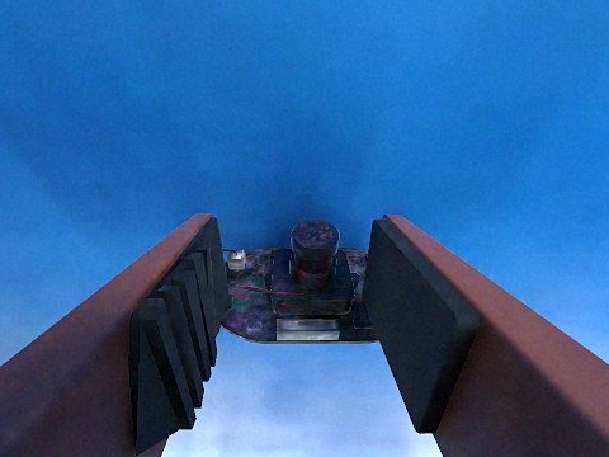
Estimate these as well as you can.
(1) Which is nearest the camera out of the point at (x=32, y=267) and the point at (x=590, y=433)?
(A) the point at (x=32, y=267)
(B) the point at (x=590, y=433)
Solution: B
(2) how far is the point at (x=29, y=453) from the point at (x=32, y=267) in real life
(A) 90 mm
(B) 61 mm
(C) 132 mm
Solution: C
(3) Guess how far the point at (x=250, y=226) is from the lens.
(A) 93 mm
(B) 25 mm
(C) 48 mm
(D) 181 mm
Solution: A
